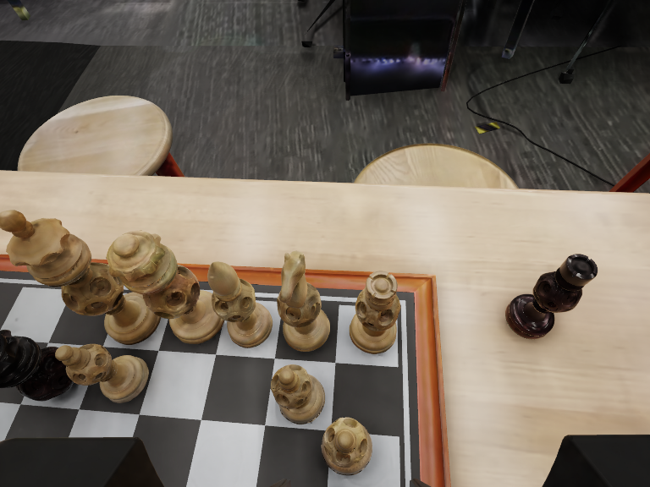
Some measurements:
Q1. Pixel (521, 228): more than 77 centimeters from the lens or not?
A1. No

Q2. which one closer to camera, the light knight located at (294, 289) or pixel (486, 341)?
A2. The light knight located at (294, 289)

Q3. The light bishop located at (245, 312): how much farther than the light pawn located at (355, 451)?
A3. Approx. 4.2 centimeters

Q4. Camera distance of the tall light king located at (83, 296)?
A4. Approx. 20.8 centimeters

